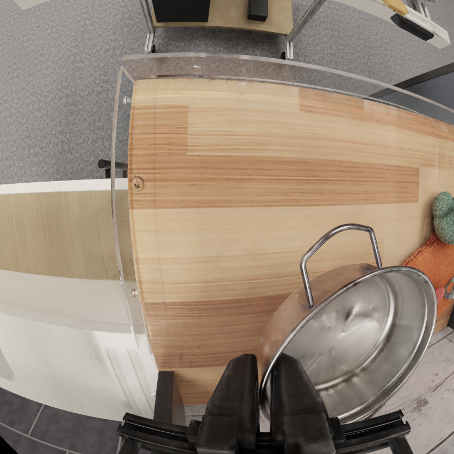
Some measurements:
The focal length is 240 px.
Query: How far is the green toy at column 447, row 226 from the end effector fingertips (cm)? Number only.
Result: 18.2
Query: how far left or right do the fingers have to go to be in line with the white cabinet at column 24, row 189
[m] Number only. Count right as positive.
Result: -0.292
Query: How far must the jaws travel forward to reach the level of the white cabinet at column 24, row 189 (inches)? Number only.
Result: 4.5
